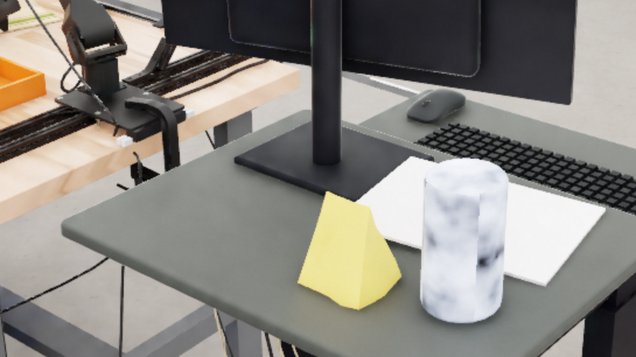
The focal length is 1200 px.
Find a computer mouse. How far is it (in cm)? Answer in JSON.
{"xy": [425, 106], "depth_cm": 198.5}
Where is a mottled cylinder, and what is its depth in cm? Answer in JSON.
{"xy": [475, 272], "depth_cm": 128.2}
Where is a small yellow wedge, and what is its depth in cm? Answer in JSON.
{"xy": [350, 279], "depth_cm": 133.4}
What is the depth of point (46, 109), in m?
2.17
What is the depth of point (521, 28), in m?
1.53
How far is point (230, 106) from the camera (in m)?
2.22
